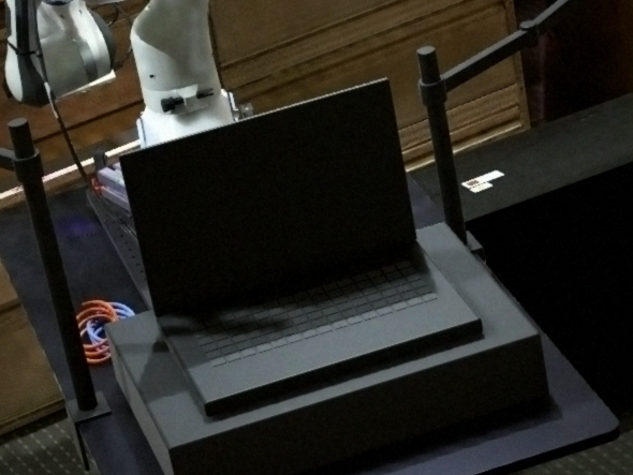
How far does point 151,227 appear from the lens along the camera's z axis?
334.0 cm

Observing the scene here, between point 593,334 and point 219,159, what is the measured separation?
1.373 meters

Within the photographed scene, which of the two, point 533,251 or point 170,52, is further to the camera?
point 533,251

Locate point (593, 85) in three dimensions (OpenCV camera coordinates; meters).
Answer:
(0.598, -0.328, 5.687)

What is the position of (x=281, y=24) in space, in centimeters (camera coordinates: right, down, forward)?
(-6.5, -39.7, 490.8)

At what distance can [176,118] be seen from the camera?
3768 millimetres

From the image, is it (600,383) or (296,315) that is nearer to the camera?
(296,315)

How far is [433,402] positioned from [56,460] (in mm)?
1690

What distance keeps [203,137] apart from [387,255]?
0.305m

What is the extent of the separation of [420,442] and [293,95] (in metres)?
1.824

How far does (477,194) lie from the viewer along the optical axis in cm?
442.1

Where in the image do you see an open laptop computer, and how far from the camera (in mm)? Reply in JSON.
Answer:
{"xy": [292, 262], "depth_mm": 3419}

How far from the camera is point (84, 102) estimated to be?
187.14 inches

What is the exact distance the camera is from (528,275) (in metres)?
4.435

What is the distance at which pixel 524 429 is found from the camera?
321.4 cm

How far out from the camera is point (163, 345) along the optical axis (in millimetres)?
3373

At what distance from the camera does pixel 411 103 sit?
200.99 inches

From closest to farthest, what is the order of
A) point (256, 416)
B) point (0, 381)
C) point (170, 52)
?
1. point (256, 416)
2. point (170, 52)
3. point (0, 381)
